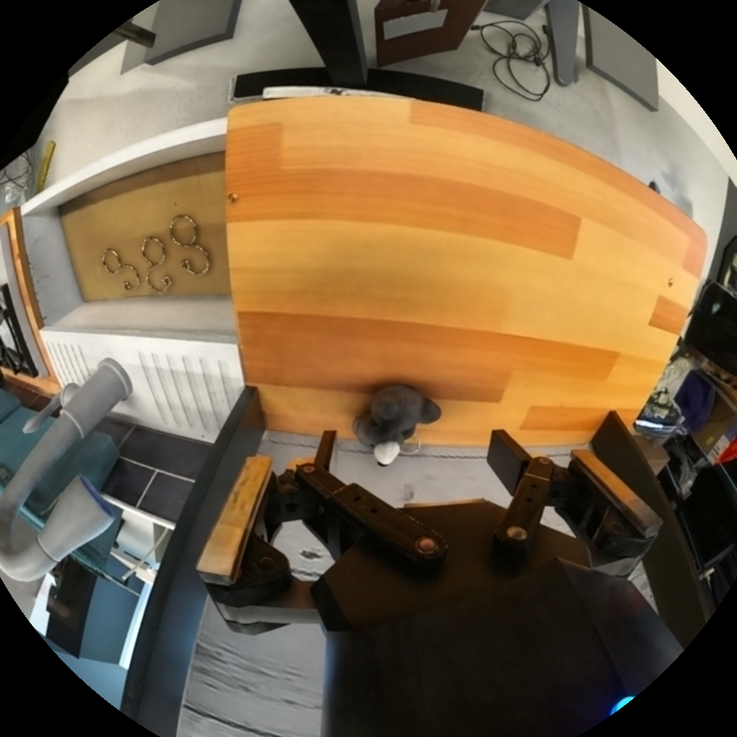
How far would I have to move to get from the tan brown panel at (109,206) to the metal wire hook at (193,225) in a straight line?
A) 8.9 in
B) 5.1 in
B
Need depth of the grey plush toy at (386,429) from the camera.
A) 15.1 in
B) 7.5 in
B
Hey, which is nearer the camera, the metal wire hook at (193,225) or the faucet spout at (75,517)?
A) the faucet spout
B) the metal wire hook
A
